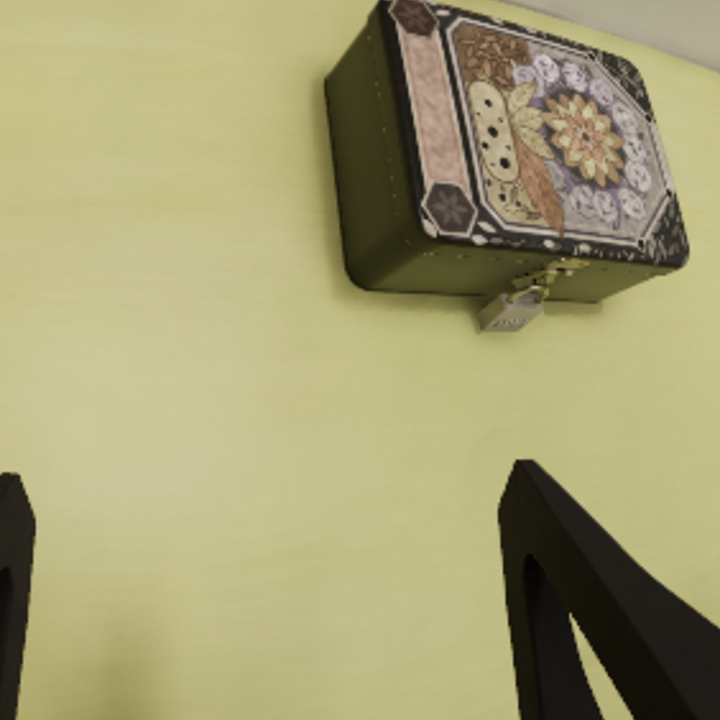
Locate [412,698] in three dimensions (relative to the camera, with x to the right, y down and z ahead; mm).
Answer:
(27, 153, 313)

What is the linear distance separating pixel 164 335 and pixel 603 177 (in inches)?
8.64

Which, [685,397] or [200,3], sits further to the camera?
[685,397]

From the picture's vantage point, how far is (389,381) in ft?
1.125

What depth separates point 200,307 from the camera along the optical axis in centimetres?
31.0

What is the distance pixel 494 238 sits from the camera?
0.983ft

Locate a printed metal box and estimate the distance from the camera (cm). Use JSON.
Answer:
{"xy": [473, 146], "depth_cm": 30.7}

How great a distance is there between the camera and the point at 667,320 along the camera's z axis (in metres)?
0.441

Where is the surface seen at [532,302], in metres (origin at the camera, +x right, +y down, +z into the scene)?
(0.085, -0.028, 0.358)

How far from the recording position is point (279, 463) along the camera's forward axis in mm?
311

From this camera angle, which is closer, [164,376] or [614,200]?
[164,376]

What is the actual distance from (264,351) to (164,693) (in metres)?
0.151

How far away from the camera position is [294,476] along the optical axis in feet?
1.025

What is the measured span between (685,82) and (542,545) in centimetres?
53.9

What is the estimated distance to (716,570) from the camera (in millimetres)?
418

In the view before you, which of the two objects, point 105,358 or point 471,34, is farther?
point 471,34

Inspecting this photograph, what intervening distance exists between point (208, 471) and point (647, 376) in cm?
26.7

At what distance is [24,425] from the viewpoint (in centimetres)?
26.7
